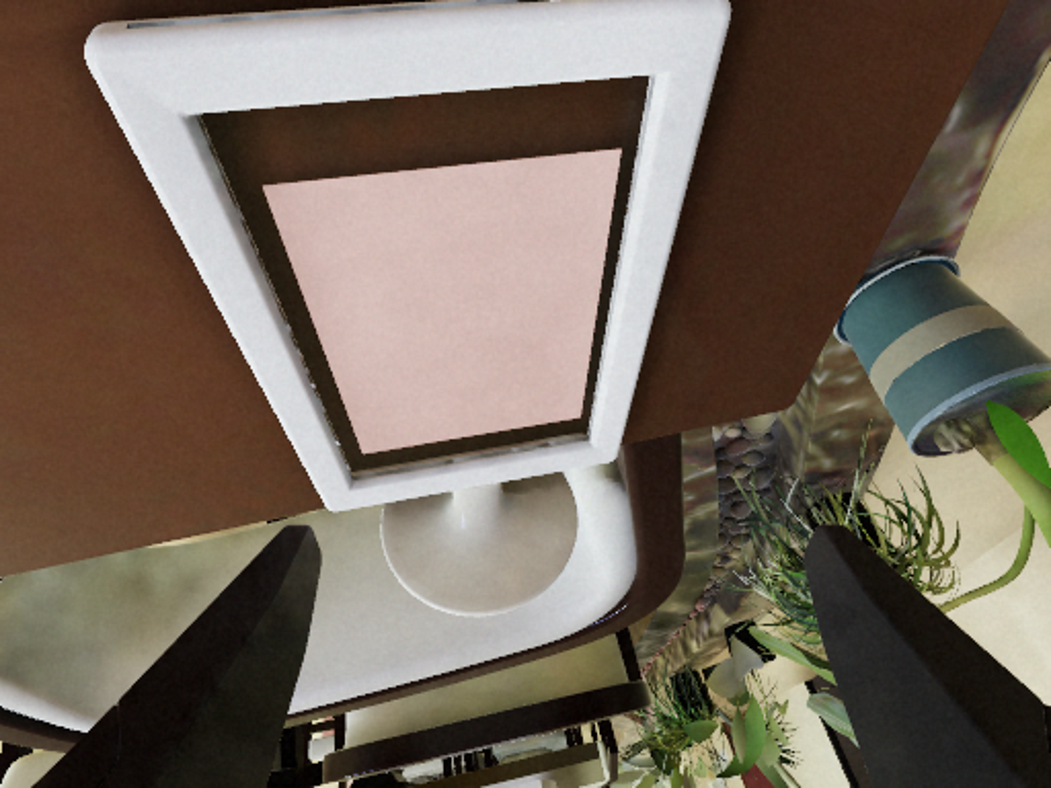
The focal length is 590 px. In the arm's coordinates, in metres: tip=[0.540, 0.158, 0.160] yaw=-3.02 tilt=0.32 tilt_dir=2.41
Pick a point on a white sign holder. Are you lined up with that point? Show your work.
White sign holder: pixel (489, 187)
Spot straight below the gripper: (485, 251)
Offset right in the picture ≈ 0.001 m
Offset up in the picture ≈ 0.018 m
Picture right, in the arm's axes = (cos(yaw), sin(yaw)) = (cos(-3.02), sin(-3.02)) = (-0.993, -0.121)
Picture up, in the arm's axes = (-sin(yaw), cos(yaw)) = (0.121, -0.993)
Move = offset right × picture right + offset up × picture up = 0.001 × (-0.993, -0.121) + 0.018 × (0.121, -0.993) = (0.001, -0.018) m
Goal = tip + move = (0.540, 0.158) + (0.001, -0.018) = (0.541, 0.140) m
Distance to move = √(0.001² + (-0.018)²) = 0.018 m
Lined up (within 0.02 m)? 0.018 < 0.02, so yes
